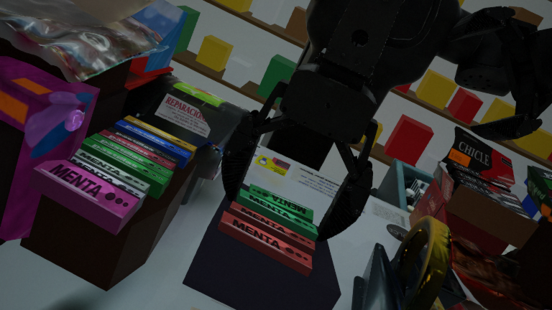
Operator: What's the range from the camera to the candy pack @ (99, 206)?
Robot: Somewhere near 0.367m.
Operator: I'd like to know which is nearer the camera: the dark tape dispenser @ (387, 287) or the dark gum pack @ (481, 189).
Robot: That's the dark tape dispenser.
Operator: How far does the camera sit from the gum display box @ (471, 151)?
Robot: Roughly 0.766m from the viewpoint.
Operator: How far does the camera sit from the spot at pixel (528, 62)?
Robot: It's roughly 0.636m from the lens.
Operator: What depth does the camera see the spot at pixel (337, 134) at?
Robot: Estimated at 0.439m.
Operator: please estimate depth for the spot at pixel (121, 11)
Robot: The spot at pixel (121, 11) sits about 0.487m away.
